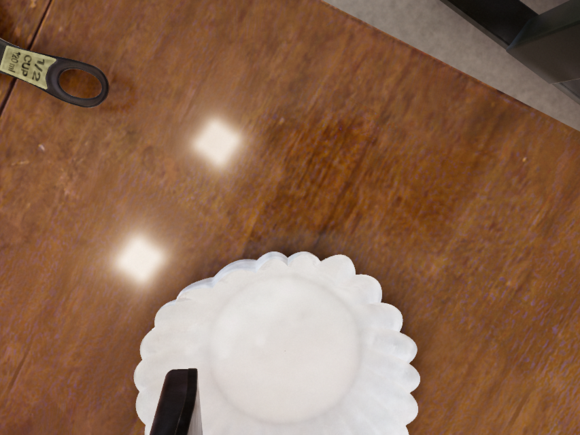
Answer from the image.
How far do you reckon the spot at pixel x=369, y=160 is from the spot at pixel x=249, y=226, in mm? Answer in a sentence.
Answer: That's roughly 80 mm.
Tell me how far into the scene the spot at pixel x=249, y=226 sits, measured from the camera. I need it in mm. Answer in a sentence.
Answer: It's about 417 mm away.
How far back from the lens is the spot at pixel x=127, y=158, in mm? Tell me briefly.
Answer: About 413 mm.
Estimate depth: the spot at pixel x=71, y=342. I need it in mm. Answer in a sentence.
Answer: I'd estimate 426 mm.
